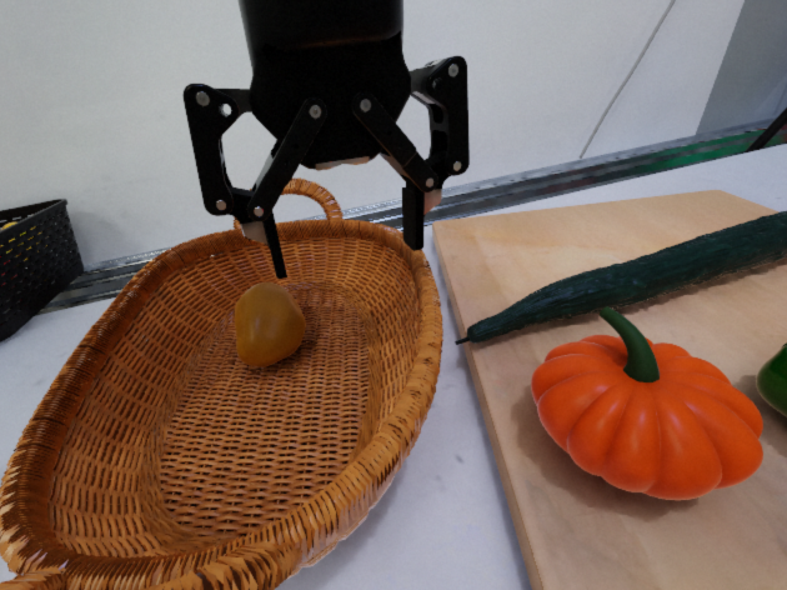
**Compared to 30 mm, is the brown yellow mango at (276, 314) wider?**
yep

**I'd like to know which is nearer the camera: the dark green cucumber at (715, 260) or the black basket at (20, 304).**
the dark green cucumber

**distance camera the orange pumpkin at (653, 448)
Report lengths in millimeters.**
approx. 140 mm

